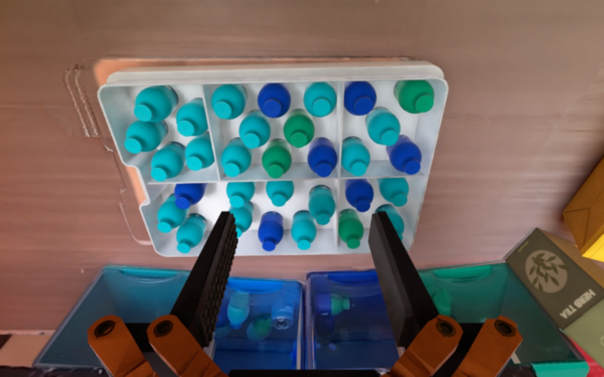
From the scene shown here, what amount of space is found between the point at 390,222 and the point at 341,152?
105 millimetres

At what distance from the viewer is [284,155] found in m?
0.251

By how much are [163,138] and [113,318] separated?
0.187 metres

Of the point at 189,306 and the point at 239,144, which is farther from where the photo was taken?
the point at 239,144

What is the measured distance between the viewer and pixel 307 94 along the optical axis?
0.225 m

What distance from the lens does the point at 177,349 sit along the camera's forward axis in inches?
3.68

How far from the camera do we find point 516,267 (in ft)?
1.111

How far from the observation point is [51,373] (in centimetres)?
25.5

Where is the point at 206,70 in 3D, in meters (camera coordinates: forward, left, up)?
(0.226, 0.071, 0.087)

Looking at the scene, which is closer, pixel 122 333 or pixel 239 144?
pixel 122 333

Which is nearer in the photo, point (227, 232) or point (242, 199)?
point (227, 232)

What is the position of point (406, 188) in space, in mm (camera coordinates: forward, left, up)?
(265, -91, 0)

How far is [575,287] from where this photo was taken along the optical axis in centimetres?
27.8

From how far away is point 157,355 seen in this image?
9.8 centimetres

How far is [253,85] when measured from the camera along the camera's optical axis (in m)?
0.249

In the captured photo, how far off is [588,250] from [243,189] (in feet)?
0.990

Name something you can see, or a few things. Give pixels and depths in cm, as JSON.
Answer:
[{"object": "small teal cylinder", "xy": [254, 131], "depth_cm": 23.2}, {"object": "small blue cylinder", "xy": [278, 101], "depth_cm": 22.0}]

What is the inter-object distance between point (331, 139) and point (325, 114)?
56 mm
